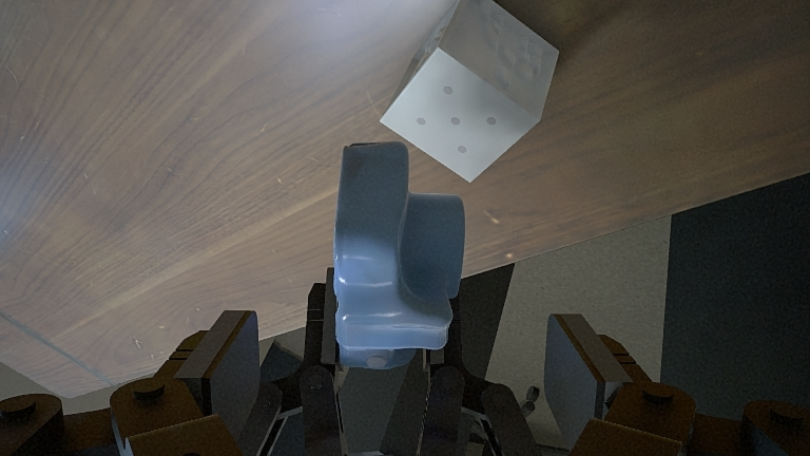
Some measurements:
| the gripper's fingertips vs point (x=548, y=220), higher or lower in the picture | Lower |
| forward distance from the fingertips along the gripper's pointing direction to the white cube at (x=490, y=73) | 13.6 cm |
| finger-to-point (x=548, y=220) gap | 25.0 cm |
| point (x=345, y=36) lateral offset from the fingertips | 2.9 cm to the left |
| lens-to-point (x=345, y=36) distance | 33.1 cm |
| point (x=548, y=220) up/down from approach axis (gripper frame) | 2.2 cm down |
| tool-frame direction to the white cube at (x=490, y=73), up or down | Up |
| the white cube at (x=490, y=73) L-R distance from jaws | 3.8 cm to the right |
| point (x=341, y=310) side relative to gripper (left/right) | Left |
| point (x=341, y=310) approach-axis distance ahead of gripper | 4.2 cm |
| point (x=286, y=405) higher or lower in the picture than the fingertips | Lower |
